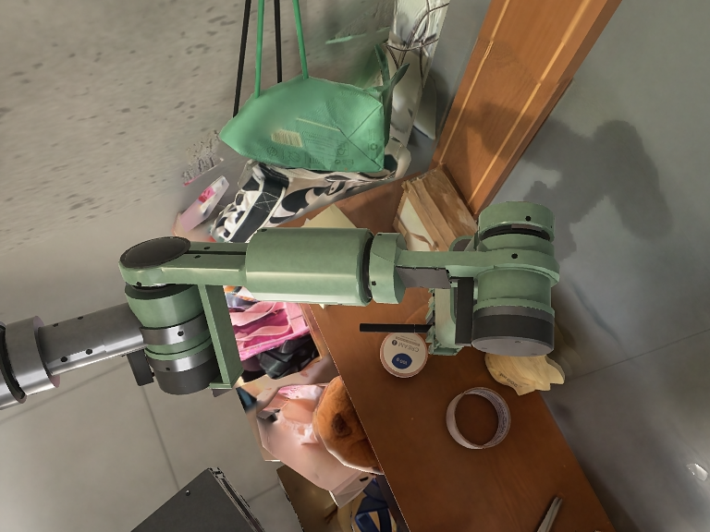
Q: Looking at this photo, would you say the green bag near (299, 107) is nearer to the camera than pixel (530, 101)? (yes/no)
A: no
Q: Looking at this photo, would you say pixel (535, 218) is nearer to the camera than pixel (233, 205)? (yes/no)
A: yes
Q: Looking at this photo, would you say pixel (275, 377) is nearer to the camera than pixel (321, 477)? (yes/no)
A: no
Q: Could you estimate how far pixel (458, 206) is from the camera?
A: 82.9 centimeters
